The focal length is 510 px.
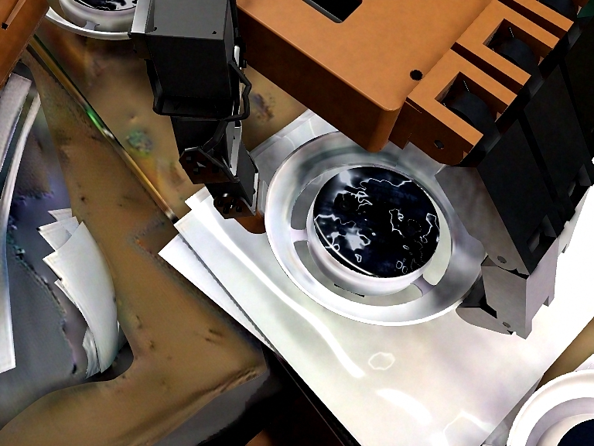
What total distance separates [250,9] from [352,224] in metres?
0.15

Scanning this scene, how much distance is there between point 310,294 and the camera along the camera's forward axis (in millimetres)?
298

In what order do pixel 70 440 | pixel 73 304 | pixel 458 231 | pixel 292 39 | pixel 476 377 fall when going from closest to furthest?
pixel 292 39 < pixel 458 231 < pixel 476 377 < pixel 70 440 < pixel 73 304

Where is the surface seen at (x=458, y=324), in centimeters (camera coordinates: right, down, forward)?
(12.3, 7.7, 38.9)

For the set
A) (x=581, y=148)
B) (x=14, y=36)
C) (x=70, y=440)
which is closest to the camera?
(x=581, y=148)

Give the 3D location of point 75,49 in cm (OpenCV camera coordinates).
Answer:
(-21.2, -16.6, 48.6)

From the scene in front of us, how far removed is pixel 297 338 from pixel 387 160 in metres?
0.15

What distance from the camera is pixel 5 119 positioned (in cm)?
54.4

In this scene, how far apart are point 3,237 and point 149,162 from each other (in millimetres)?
158

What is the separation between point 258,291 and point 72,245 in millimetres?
180

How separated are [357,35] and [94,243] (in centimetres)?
34.3

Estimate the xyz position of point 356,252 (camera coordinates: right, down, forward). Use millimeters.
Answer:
(37, 18, 316)

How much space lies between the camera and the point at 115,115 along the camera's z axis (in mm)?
462

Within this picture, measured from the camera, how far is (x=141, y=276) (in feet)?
1.48

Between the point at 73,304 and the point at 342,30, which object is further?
the point at 73,304

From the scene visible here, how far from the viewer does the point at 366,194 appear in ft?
1.11

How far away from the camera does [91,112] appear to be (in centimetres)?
46.8

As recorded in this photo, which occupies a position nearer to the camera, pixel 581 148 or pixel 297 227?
pixel 581 148

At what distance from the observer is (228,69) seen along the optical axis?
21.8 centimetres

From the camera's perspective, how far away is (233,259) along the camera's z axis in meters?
0.40

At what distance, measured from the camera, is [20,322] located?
0.48 m

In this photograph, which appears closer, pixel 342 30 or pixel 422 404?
pixel 342 30

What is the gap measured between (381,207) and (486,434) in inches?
7.10
